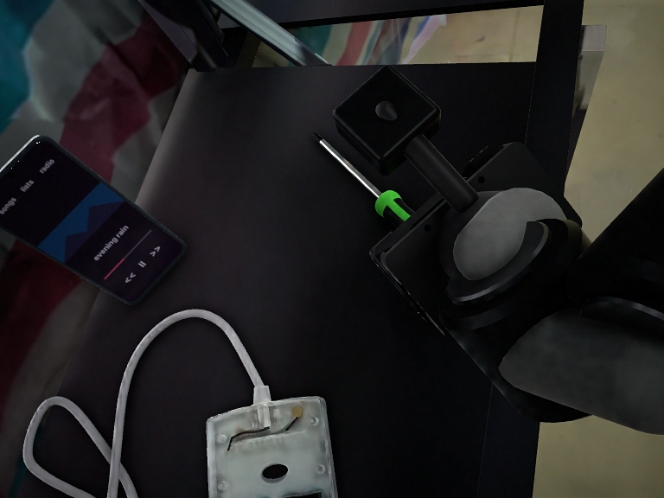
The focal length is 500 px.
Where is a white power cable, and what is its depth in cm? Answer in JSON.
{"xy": [115, 474], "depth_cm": 39.0}
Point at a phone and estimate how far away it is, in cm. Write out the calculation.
Pixel: (95, 218)
Endpoints: (3, 166), (155, 284)
Size in the image = sqrt((155 - 3)**2 + (284 - 166)**2) = 192 px
Physical size ~ 15.4 cm
Distance from the camera = focal length * physical size / size in the image = 500 * 15.4 / 192 = 40.1 cm
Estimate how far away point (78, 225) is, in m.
0.40
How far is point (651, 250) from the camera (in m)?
0.11
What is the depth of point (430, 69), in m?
0.47
